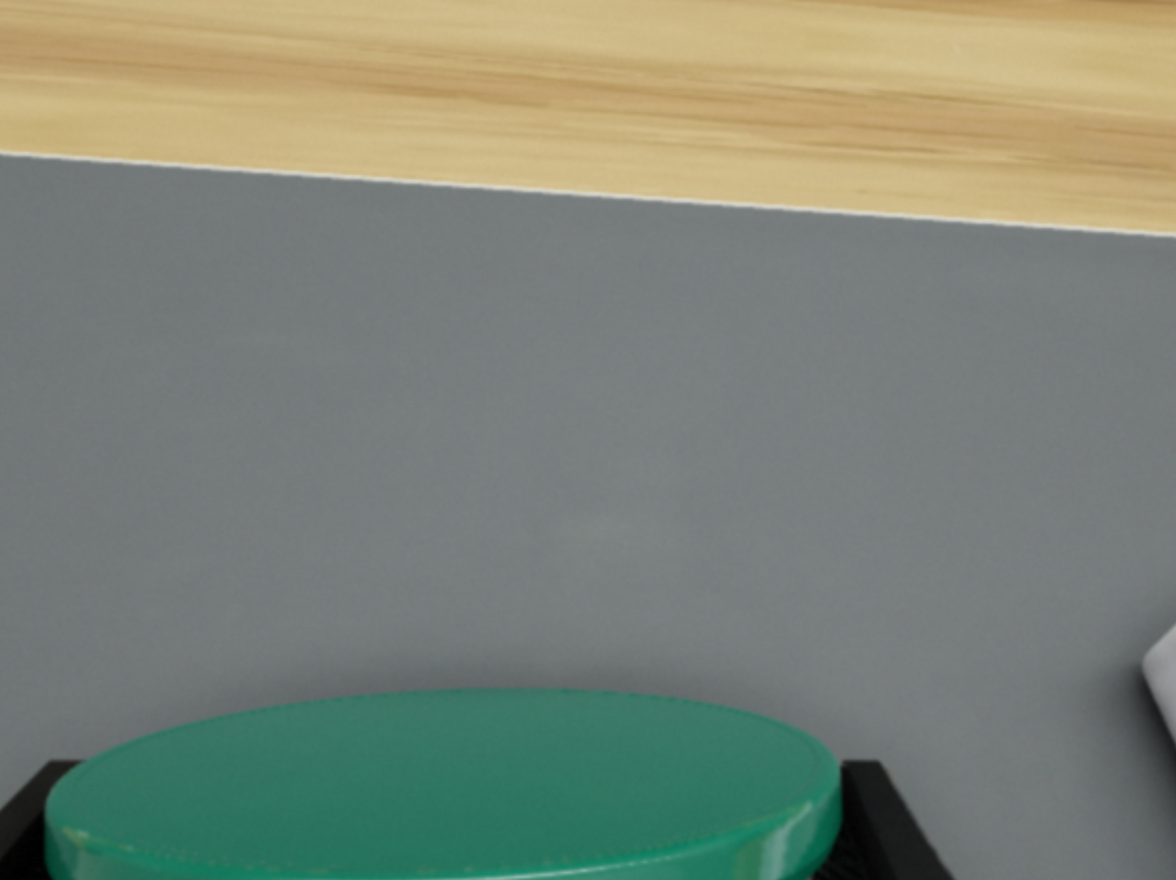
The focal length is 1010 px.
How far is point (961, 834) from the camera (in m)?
0.154
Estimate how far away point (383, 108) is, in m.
0.246
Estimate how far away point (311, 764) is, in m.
0.111
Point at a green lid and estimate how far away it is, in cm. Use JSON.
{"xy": [243, 864], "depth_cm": 7.9}
